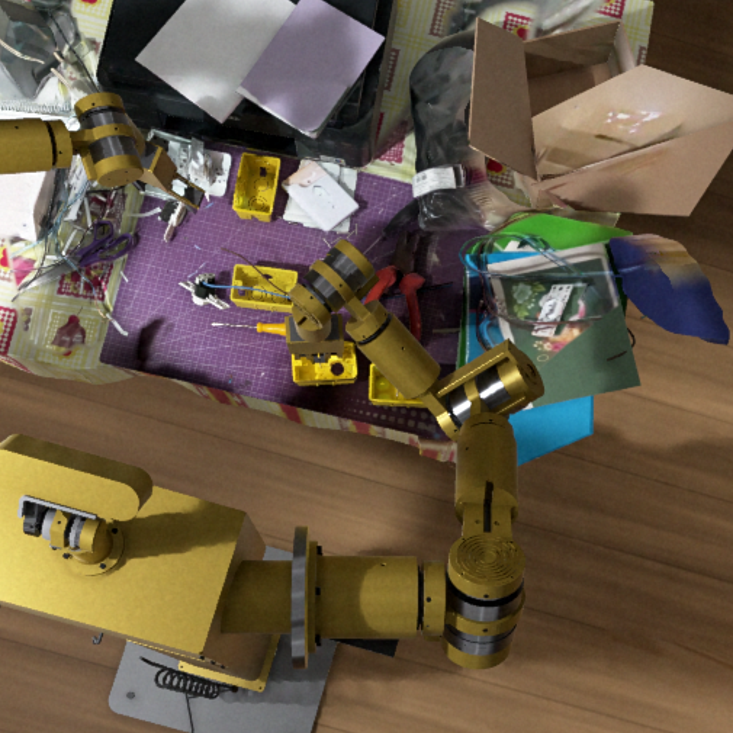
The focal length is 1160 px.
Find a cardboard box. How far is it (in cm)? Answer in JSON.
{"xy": [592, 163], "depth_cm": 190.7}
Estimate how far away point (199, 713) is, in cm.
255.4
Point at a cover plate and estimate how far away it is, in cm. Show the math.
Location: (324, 196)
Edges: (296, 171), (343, 221)
Size in pixels = √((343 - 296)² + (221 - 171)²) = 69 px
Physical size ≈ 12.0 cm
Distance from the camera = focal length · physical size / size in pixels = 1160 · 12.0 / 69 = 201.7 cm
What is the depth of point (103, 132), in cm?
149.5
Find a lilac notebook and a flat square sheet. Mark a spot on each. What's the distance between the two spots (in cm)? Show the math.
Lilac notebook: at (308, 68), depth ≈ 187.5 cm
Flat square sheet: at (214, 23), depth ≈ 188.1 cm
Difference in the image plane ≈ 17.2 cm
Depth difference = 188.1 - 187.5 = 0.6 cm
Straight-line distance = √(difference in the image plane² + depth difference²) = √(17.2² + 0.6²) = 17.2 cm
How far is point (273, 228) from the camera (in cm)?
199.2
